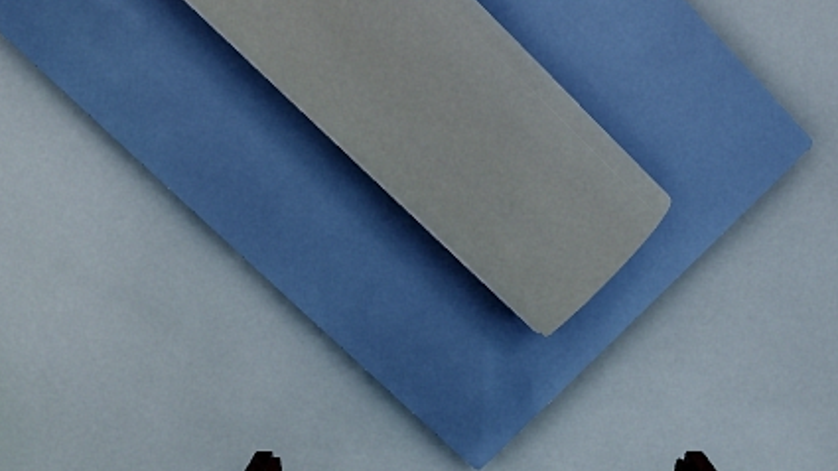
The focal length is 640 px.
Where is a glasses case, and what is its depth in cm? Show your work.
Position in the image: (549, 245)
Edge pixels: (349, 156), (486, 10)
Span in pixels = sqrt((486 - 349)^2 + (156 - 10)^2) = 200 px
Real span ≈ 5.3 cm
Depth = focal length * real span / span in pixels = 640 * 5.3 / 200 = 17.0 cm
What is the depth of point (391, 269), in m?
0.20
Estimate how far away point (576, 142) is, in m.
0.17
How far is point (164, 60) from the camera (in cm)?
18.9
